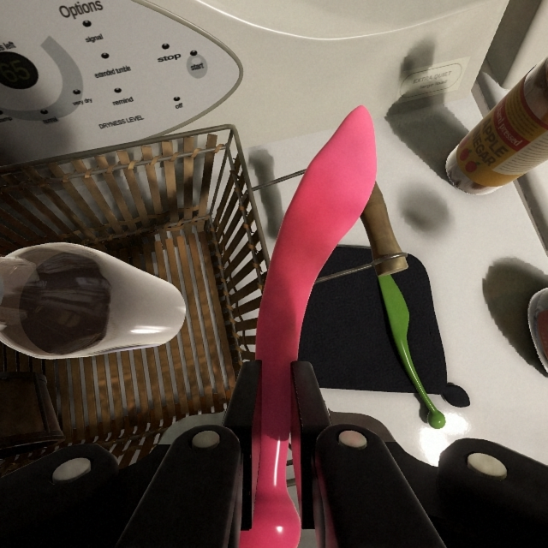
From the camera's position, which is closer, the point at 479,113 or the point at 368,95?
the point at 368,95

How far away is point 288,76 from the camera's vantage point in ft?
0.89

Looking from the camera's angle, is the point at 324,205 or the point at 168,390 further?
the point at 168,390

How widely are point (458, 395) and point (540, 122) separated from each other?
22.9 centimetres

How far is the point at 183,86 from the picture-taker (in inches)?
10.13

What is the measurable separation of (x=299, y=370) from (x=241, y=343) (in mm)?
182

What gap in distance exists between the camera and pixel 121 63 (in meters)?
0.23

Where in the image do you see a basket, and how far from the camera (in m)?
(219, 396), 0.264 m

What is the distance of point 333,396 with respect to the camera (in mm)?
268

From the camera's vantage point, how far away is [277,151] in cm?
31.7

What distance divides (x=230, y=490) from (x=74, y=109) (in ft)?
1.07

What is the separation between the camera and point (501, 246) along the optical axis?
294 millimetres

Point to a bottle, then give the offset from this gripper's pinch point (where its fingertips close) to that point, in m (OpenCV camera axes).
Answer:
(57, 281), offset (-0.101, -0.035, 0.039)

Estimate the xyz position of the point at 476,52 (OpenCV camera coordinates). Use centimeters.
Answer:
(20.8, -22.7, 29.0)

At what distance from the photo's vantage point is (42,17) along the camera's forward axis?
8.04 inches

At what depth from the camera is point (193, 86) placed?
0.26 meters

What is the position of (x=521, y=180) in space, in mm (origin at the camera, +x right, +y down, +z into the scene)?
(276, -105, 316)

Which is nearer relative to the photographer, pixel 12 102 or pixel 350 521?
pixel 350 521

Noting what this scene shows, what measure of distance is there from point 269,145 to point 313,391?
304 millimetres
